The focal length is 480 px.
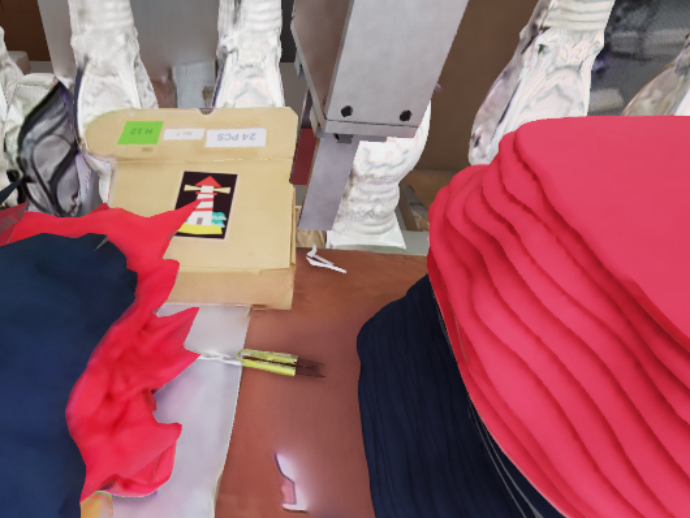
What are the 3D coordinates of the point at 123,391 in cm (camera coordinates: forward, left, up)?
(42.2, 21.8, -13.0)

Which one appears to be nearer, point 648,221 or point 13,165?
point 648,221

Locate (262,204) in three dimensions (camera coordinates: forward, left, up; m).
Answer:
(0.658, 0.120, 0.071)

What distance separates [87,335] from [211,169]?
1.100 feet

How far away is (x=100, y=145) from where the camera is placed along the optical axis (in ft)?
2.21

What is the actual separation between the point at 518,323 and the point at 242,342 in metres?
0.35

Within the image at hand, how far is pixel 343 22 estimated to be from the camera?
0.702ft

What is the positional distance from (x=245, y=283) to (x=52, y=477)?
337 millimetres

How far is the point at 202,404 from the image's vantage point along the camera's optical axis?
48.2 cm

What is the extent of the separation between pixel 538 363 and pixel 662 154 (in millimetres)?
208

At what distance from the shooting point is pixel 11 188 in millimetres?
506

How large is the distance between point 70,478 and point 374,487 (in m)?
0.28

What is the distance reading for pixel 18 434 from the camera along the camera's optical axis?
333mm

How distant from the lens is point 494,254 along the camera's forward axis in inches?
14.14

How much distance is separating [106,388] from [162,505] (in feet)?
0.40

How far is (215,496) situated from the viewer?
1.318 feet

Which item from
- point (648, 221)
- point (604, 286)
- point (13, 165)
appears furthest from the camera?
point (13, 165)

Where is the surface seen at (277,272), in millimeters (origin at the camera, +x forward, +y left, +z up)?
(607, 91, -19)

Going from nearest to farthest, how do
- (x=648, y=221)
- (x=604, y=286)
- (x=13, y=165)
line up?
(x=604, y=286) < (x=648, y=221) < (x=13, y=165)

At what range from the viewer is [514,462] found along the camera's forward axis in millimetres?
289

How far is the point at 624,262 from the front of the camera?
29.7 cm
